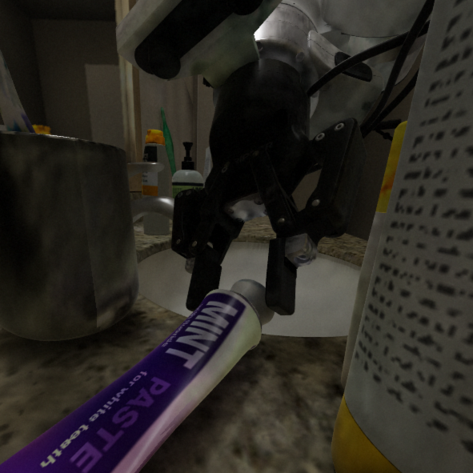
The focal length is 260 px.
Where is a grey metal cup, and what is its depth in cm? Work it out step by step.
Pixel: (86, 283)
Opposite edges: (39, 133), (61, 340)
Size in pixels = sqrt((61 - 39)**2 + (340 - 133)**2) = 208 px
True size ~ 10.2 cm
Distance = focal length * true size / size in pixels = 260 * 10.2 / 208 = 12.8 cm
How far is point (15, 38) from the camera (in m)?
0.29
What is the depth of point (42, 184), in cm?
11.8
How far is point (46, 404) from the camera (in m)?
0.11
